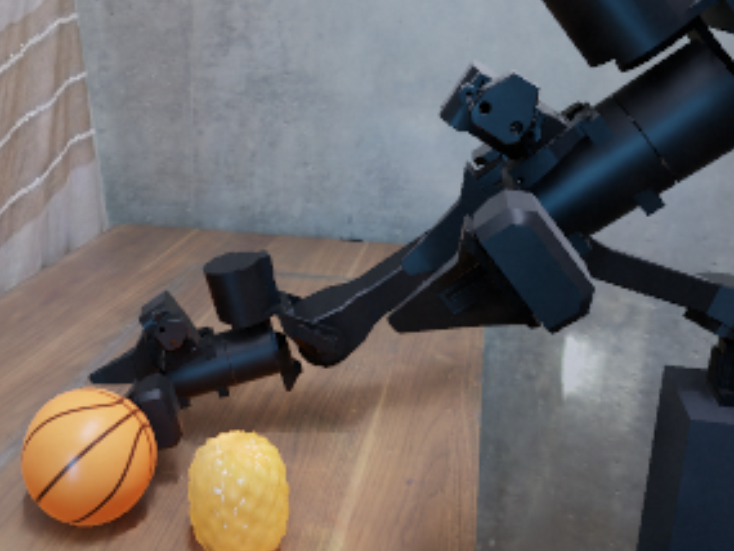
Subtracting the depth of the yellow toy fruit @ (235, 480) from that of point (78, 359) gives thirty-seven centimetres.
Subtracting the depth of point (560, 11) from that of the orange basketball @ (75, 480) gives twenty-three centimetres.
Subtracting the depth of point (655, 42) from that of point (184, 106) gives one hundred twelve centimetres.
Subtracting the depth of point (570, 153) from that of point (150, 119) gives one hundred eleven centimetres.
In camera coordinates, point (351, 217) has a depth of one hundred fifty-three centimetres.
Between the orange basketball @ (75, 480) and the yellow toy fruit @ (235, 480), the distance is thirteen centimetres.
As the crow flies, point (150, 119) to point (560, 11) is one hundred twenty-six centimetres.
